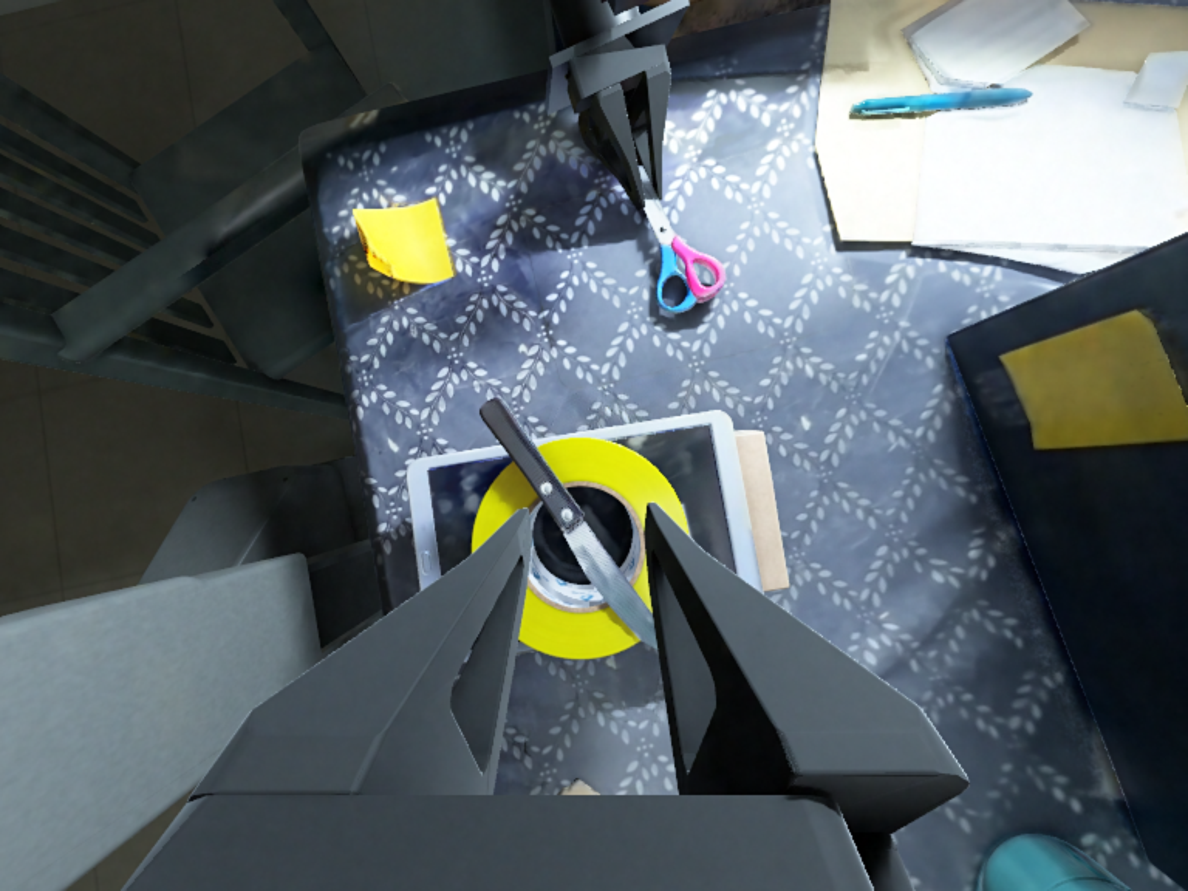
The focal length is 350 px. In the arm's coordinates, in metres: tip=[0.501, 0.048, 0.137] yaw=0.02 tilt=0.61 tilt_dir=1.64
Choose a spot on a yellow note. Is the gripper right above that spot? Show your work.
Yellow note: pixel (1145, 396)
Where the gripper would land: (596, 489)
Error right in the picture ≈ 0.310 m
Error up in the picture ≈ 0.058 m
Picture right, in the arm's axes = (cos(yaw), sin(yaw)) = (cos(0.02), sin(0.02)) = (1.000, 0.020)
Picture up, in the arm's axes = (-sin(yaw), cos(yaw)) = (-0.020, 1.000)
Move = error right × picture right + error up × picture up = 0.310 × (1.000, 0.020) + 0.058 × (-0.020, 1.000) = (0.309, 0.064) m
Goal = tip + move = (0.501, 0.048) + (0.309, 0.064) = (0.810, 0.112) m
Length of the move = √(0.309² + 0.064²) = 0.316 m
Lined up (within 0.02 m)? 0.316 ≥ 0.02, so no
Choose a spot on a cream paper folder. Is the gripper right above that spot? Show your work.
Cream paper folder: pixel (870, 209)
Where the gripper would land: (596, 489)
Error right in the picture ≈ 0.236 m
Error up in the picture ≈ 0.240 m
Picture right, in the arm's axes = (cos(yaw), sin(yaw)) = (cos(0.02), sin(0.02)) = (1.000, 0.020)
Picture up, in the arm's axes = (-sin(yaw), cos(yaw)) = (-0.020, 1.000)
Move = error right × picture right + error up × picture up = 0.236 × (1.000, 0.020) + 0.240 × (-0.020, 1.000) = (0.231, 0.245) m
Goal = tip + move = (0.501, 0.048) + (0.231, 0.245) = (0.732, 0.293) m
Length of the move = √(0.231² + 0.245²) = 0.337 m
Lined up (within 0.02 m)? 0.337 ≥ 0.02, so no
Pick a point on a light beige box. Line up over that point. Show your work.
Light beige box: pixel (760, 501)
Where the gripper would land: (596, 489)
Error right in the picture ≈ 0.127 m
Error up in the picture ≈ -0.011 m
Picture right, in the arm's axes = (cos(yaw), sin(yaw)) = (cos(0.02), sin(0.02)) = (1.000, 0.020)
Picture up, in the arm's axes = (-sin(yaw), cos(yaw)) = (-0.020, 1.000)
Move = error right × picture right + error up × picture up = 0.127 × (1.000, 0.020) + (-0.011) × (-0.020, 1.000) = (0.127, -0.008) m
Goal = tip + move = (0.501, 0.048) + (0.127, -0.008) = (0.628, 0.040) m
Length of the move = √(0.127² + (-0.008)²) = 0.127 m
Lined up before the move (within 0.02 m)? 0.127 ≥ 0.02, so no
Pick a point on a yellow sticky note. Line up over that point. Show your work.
Yellow sticky note: pixel (404, 231)
Where the gripper would land: (596, 489)
Error right in the picture ≈ -0.175 m
Error up in the picture ≈ 0.229 m
Picture right, in the arm's axes = (cos(yaw), sin(yaw)) = (cos(0.02), sin(0.02)) = (1.000, 0.020)
Picture up, in the arm's axes = (-sin(yaw), cos(yaw)) = (-0.020, 1.000)
Move = error right × picture right + error up × picture up = -0.175 × (1.000, 0.020) + 0.229 × (-0.020, 1.000) = (-0.180, 0.226) m
Goal = tip + move = (0.501, 0.048) + (-0.180, 0.226) = (0.321, 0.274) m
Length of the move = √((-0.180)² + 0.226²) = 0.289 m
Lined up before the move (within 0.02 m)? 0.289 ≥ 0.02, so no
